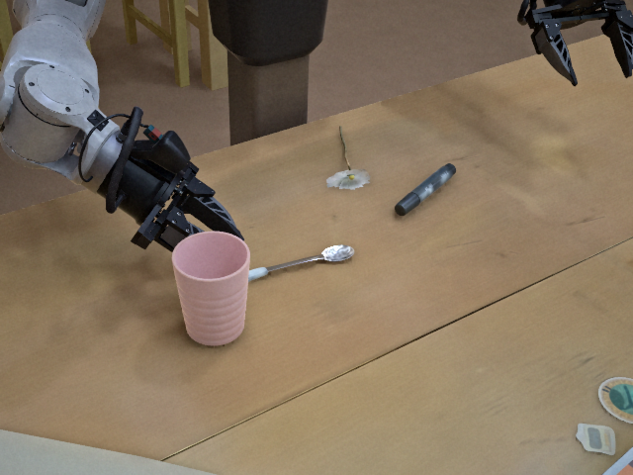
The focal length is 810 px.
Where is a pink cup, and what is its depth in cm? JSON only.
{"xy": [207, 293], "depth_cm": 81.6}
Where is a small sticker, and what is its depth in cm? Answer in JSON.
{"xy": [601, 435], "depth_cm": 79.9}
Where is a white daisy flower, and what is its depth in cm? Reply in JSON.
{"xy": [354, 175], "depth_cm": 111.4}
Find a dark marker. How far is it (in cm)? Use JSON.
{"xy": [429, 184], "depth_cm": 109.9}
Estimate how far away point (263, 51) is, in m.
1.16
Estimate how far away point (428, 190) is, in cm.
109.4
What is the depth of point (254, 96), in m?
1.22
